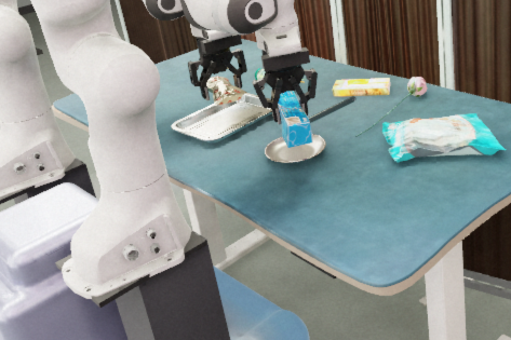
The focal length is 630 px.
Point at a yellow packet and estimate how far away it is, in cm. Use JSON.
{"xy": [341, 91], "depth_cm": 165.5}
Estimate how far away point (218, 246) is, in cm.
220.6
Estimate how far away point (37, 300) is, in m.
1.123
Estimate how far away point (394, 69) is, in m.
1.918
